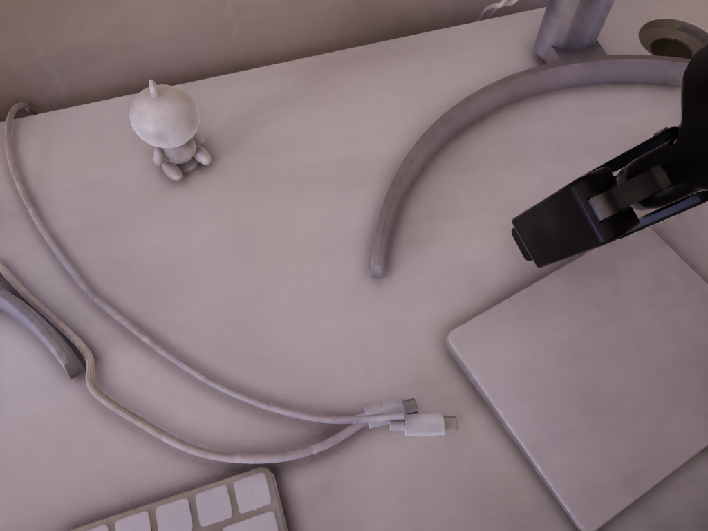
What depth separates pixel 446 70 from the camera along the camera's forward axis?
42.7cm

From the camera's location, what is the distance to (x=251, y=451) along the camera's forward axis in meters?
0.27

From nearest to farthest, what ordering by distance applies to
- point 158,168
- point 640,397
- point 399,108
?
1. point 640,397
2. point 158,168
3. point 399,108

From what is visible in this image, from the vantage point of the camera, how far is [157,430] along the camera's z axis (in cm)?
25.3

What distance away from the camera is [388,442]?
27.3 centimetres

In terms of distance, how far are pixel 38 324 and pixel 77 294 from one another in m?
0.03

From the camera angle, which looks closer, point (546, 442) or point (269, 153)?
point (546, 442)

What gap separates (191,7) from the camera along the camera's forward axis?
1.314 feet

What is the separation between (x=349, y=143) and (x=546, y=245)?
0.654ft

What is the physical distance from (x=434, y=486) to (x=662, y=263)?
19.9 cm

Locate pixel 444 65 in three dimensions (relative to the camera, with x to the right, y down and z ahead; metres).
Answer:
(0.077, -0.169, 0.431)

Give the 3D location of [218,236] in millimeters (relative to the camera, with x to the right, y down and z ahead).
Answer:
(-91, -20, 341)

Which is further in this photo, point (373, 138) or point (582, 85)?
point (582, 85)

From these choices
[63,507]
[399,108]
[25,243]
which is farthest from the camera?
[399,108]

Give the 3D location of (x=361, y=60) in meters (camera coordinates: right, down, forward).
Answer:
(0.007, -0.175, 0.433)

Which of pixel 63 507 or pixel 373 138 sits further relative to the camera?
pixel 373 138

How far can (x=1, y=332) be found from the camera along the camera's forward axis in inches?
12.00

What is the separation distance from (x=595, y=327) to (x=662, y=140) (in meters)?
0.12

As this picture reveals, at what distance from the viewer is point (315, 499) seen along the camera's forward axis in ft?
0.85

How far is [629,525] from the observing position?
0.830 ft

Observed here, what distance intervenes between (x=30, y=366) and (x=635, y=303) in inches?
14.11

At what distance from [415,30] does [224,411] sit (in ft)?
1.29

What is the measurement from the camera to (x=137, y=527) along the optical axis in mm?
241
